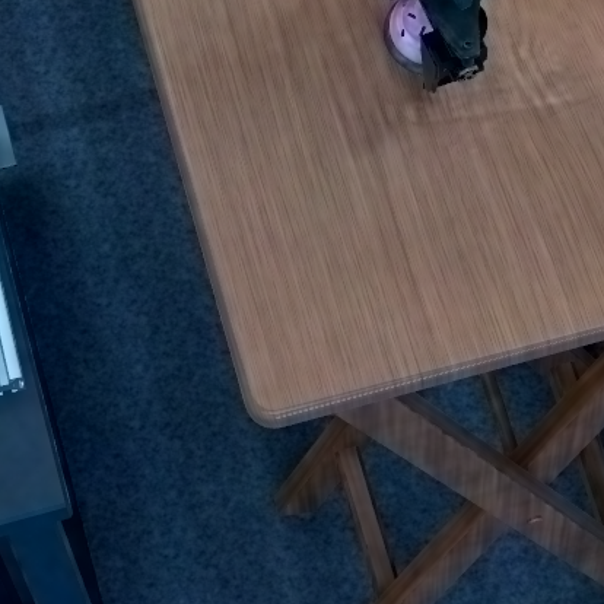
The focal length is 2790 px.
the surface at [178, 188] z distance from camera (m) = 2.22
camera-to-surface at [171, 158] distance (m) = 2.23
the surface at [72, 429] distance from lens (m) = 2.15
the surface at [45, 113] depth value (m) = 2.25
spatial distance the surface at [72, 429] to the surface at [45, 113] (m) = 0.27
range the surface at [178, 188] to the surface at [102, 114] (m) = 0.09
